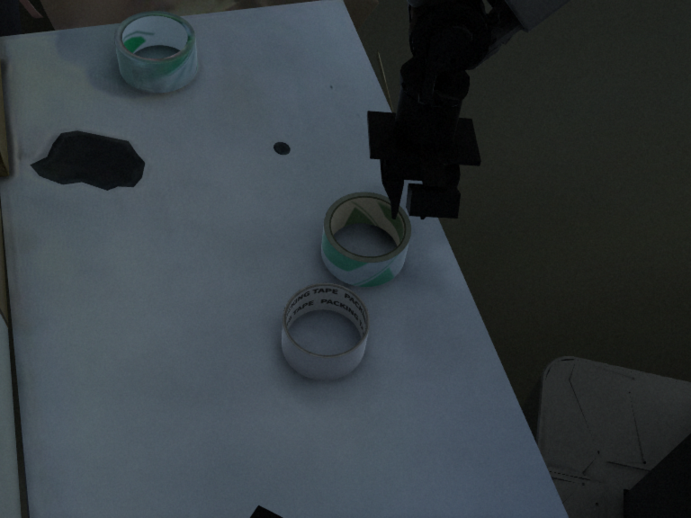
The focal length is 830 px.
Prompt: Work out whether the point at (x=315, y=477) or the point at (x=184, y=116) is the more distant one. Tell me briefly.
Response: Looks like the point at (x=184, y=116).

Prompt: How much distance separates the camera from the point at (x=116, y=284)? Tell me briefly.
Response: Close to 847 millimeters.

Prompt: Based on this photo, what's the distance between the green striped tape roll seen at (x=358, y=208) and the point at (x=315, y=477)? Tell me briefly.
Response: About 292 millimeters, straight-line.

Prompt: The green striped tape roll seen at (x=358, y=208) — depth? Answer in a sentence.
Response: That's 893 millimeters.

